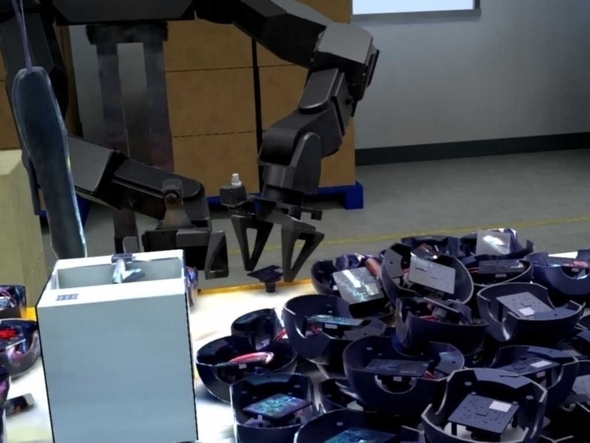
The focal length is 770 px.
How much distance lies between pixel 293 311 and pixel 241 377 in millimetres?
87

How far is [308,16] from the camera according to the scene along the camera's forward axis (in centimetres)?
135.5

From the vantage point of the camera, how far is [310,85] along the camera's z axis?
1126 mm

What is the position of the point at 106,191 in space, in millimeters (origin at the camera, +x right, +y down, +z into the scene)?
(-307, -49, 1263)

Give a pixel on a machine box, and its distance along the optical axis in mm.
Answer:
(143, 314), 646 mm

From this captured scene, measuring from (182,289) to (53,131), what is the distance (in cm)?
23.8

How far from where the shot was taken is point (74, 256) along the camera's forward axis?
2.731ft

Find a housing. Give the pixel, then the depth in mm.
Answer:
(440,284), 841 mm

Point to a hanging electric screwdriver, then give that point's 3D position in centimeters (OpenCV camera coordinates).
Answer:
[50,136], at (-24.4, -8.5, 77.1)

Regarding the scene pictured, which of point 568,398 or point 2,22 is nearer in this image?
point 568,398

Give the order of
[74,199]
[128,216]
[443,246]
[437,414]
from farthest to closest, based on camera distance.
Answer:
[128,216], [443,246], [74,199], [437,414]

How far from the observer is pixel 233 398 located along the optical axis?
27.53 inches

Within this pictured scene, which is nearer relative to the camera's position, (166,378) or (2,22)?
(166,378)

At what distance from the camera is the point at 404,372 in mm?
642

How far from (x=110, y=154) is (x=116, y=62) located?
0.418m

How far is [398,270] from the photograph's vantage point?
0.832m

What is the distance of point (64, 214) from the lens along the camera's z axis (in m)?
0.811

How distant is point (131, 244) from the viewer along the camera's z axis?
1088 millimetres

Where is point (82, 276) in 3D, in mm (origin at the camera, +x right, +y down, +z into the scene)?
(-202, 52, 732)

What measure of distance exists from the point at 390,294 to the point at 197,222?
1.416ft
